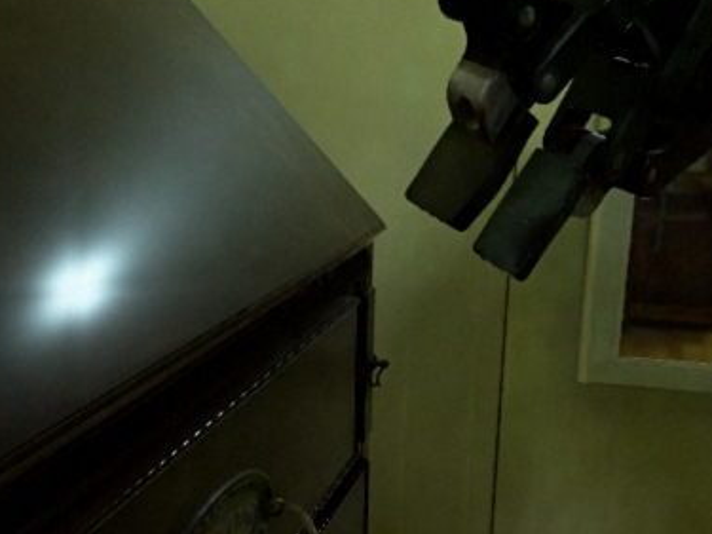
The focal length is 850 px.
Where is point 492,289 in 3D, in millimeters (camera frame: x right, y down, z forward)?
(161, 27, 978)

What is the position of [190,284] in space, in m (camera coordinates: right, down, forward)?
(-0.058, 0.007, 0.320)

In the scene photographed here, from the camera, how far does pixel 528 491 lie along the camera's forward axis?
3.346ft

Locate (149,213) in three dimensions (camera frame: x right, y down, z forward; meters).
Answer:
(-0.074, -0.019, 0.332)

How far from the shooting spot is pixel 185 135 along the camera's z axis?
0.401 meters

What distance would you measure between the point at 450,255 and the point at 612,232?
196 mm

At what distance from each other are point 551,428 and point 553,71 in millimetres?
837

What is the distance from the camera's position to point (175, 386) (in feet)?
1.022

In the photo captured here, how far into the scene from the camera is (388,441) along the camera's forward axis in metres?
1.065

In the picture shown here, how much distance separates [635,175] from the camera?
251 millimetres

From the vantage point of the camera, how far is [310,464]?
1.455 feet

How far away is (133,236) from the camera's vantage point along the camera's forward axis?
1.031 ft

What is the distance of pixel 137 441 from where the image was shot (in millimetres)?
292

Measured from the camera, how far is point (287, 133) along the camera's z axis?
1.649ft
